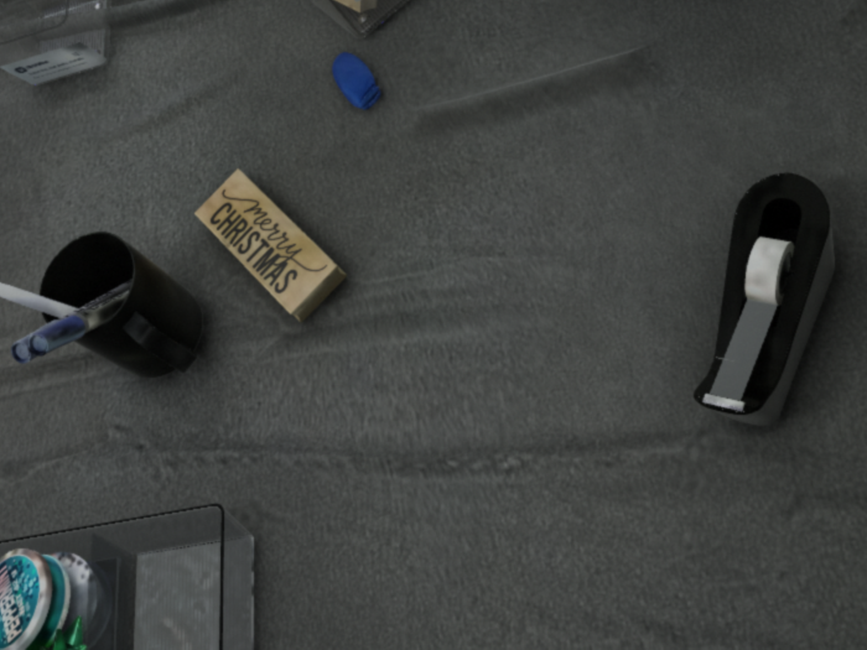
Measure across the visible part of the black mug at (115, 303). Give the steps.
Real size ~ 13.0 cm
Opposite edges: (54, 256), (193, 363)
Size in pixels = sqrt((193 - 54)**2 + (363 - 256)**2) = 175 px
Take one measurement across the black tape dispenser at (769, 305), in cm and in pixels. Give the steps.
Real size ~ 16.5 cm
Opposite edges: (743, 422), (799, 174)
Size in pixels = sqrt((799 - 743)**2 + (422 - 174)**2) = 254 px
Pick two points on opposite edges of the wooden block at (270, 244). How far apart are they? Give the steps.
Real size ~ 5.0 cm
Opposite edges: (247, 268), (293, 222)
Size in pixels = sqrt((293 - 247)**2 + (268 - 222)**2) = 65 px
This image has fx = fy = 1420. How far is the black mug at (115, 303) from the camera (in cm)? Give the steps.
Distance from the camera = focal length * real size / size in pixels = 1420 * 13.0 / 175 = 105.5 cm
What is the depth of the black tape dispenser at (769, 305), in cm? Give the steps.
Distance from the camera = focal length * real size / size in pixels = 1420 * 16.5 / 254 = 92.2 cm
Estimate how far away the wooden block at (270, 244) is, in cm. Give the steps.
Distance from the camera = focal length * real size / size in pixels = 1420 * 5.0 / 65 = 109.2 cm
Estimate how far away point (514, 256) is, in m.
1.024
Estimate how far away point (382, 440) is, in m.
1.011
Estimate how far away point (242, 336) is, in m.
1.087
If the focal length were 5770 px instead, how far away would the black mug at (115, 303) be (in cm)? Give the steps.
Distance from the camera = focal length * real size / size in pixels = 5770 * 13.0 / 175 = 428.6 cm
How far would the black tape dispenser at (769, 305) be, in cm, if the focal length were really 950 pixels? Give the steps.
Distance from the camera = focal length * real size / size in pixels = 950 * 16.5 / 254 = 61.7 cm
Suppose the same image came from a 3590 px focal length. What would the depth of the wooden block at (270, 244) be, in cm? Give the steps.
Distance from the camera = focal length * real size / size in pixels = 3590 * 5.0 / 65 = 276.2 cm
